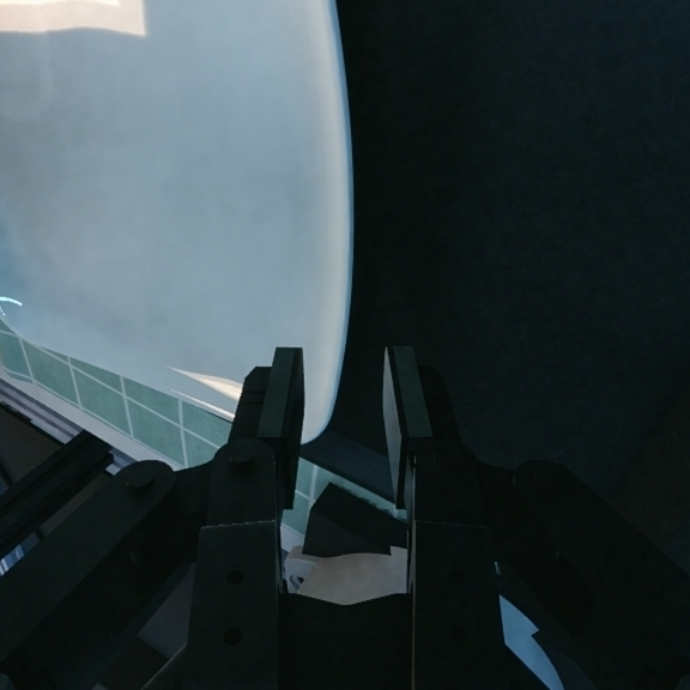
<question>The spot at pixel (210, 291) is how far from the camera in centimetres?</question>
<answer>Looks like 26.9 cm.</answer>
<question>how far left or right do the fingers have to go to be in line with the spot at pixel (530, 328)
(Unit: centimetres)</question>
<answer>Maybe 6.7 cm to the right.</answer>
<question>Sideways move to line up with the spot at pixel (210, 291), please. (Unit: centimetres)</question>
<answer>Best guess: 6.2 cm to the left.</answer>
